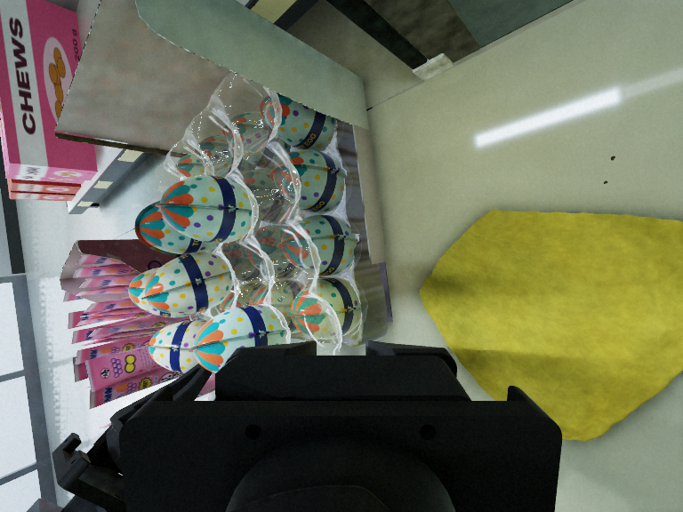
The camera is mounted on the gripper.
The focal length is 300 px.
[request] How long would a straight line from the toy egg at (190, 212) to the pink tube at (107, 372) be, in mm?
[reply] approx. 322 mm
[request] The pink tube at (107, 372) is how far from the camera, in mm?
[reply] approx. 381 mm
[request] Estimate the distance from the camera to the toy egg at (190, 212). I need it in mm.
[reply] approx. 196 mm
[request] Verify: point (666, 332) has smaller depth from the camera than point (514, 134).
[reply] yes
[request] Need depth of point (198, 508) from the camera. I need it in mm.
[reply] approx. 72 mm
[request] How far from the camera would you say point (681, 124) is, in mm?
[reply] approx. 146 mm
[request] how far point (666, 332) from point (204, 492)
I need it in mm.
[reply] approx. 201 mm
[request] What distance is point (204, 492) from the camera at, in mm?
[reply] approx. 72 mm
